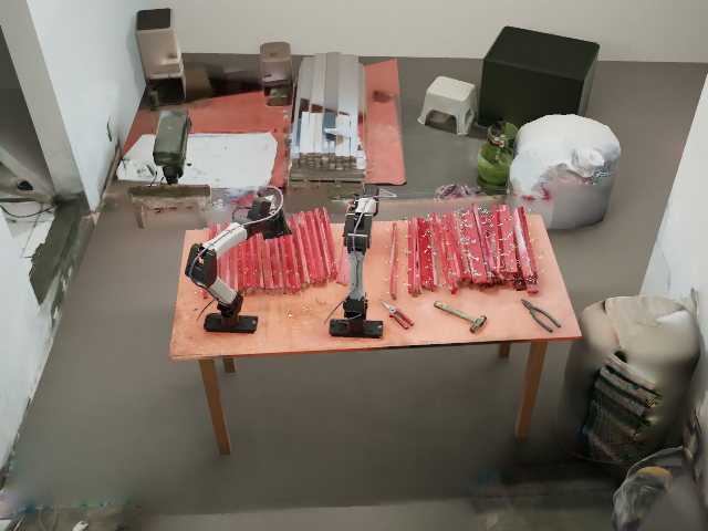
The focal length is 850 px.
Query: Estimate the distance that separates the rail at pixel (277,282) and pixel (350,249). (in meters) Roughly is fine.
Result: 0.5
Query: Relative to the camera, is pixel (418,242) farther off than pixel (248,231)?
Result: yes
Query: Q: distance between pixel (418,242) and pixel (393,314)? (in meters) Roughly is fine.
Result: 0.4
Query: Is the rail at pixel (277,282) less than 1.4 m out from the lens?
Result: no
